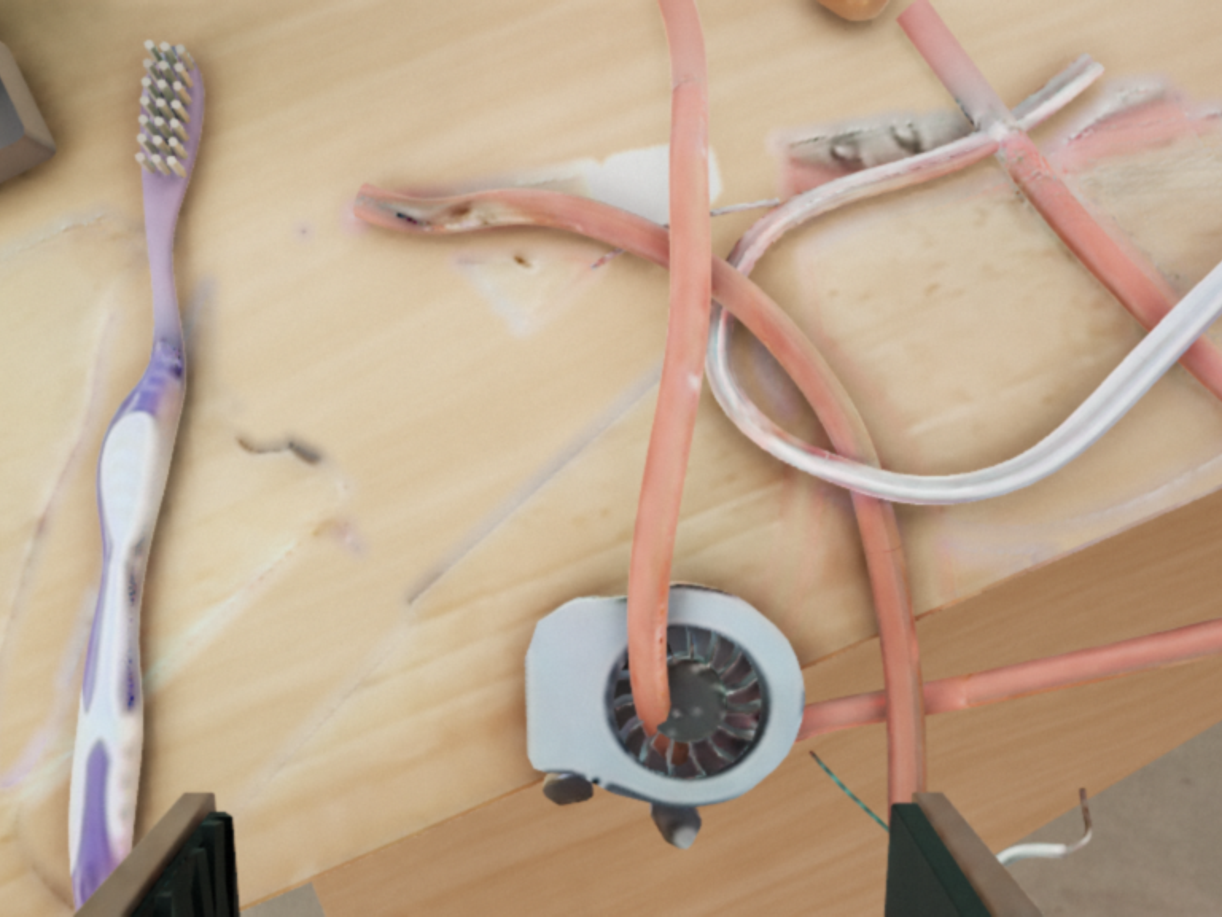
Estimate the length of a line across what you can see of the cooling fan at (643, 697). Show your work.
Real size ≈ 5.8 cm
Edge pixels: (525, 655), (788, 750)
Size in pixels = √((788 − 525)² + (750 − 655)²) = 280 px
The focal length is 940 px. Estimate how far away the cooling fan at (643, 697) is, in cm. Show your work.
Distance from the camera = focal length × real size / size in pixels = 940 × 5.8 / 280 = 19.5 cm
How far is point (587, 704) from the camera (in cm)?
19.3
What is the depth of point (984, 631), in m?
0.538
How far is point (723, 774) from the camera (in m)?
0.193
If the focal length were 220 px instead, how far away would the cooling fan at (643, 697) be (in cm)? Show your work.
Distance from the camera = focal length × real size / size in pixels = 220 × 5.8 / 280 = 4.6 cm
